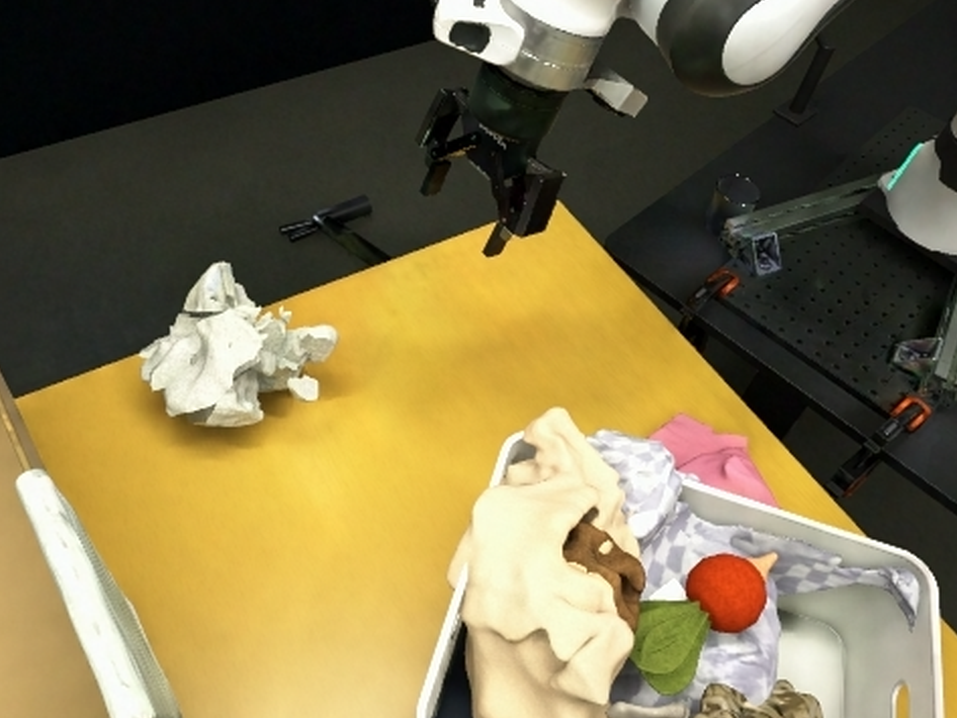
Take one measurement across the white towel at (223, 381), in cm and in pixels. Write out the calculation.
Actual size ≈ 14.0 cm
Opposite edges: (197, 424), (266, 313)
Apparent size = √((266 − 197)² + (424 − 313)²) = 131 px
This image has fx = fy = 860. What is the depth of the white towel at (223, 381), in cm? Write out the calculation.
Distance from the camera = focal length × actual size ÷ apparent size = 860 × 14.0 ÷ 131 = 91.9 cm
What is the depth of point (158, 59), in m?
2.315
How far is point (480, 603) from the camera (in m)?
0.698
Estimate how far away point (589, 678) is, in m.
0.650
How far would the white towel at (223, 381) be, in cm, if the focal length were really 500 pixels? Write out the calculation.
Distance from the camera = focal length × actual size ÷ apparent size = 500 × 14.0 ÷ 131 = 53.4 cm
